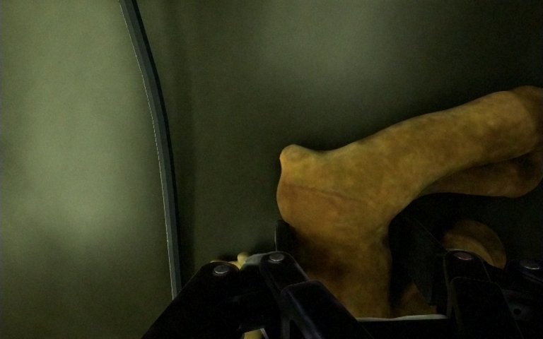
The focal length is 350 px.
Is the spot at (x=310, y=117) to the gripper's left or to its right?
left
The spot at (x=20, y=225), left of the hand or right of it?
left
What's the spacing between the jaw tips and the spot at (x=335, y=42) in cm? Just the number.
9.2
Along the line the hand is pointing, how far ahead of the fingertips does the spot at (x=20, y=225) lie in cm? Just the number.
2.0
